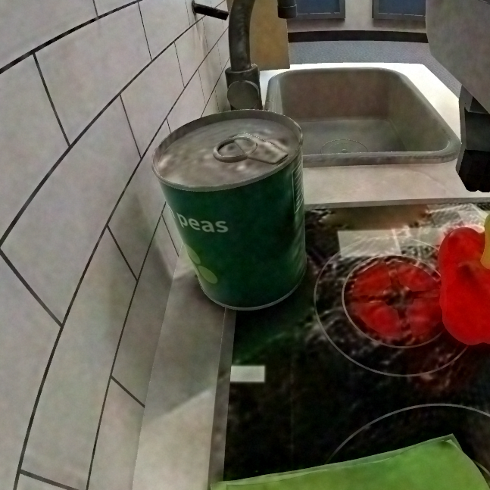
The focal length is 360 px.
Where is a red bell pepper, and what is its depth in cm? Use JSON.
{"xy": [472, 298], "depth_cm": 12.4}
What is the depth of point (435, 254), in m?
0.201
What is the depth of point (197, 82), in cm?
27.2
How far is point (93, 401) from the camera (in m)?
0.112
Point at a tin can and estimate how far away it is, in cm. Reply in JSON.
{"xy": [236, 193], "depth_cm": 13.0}
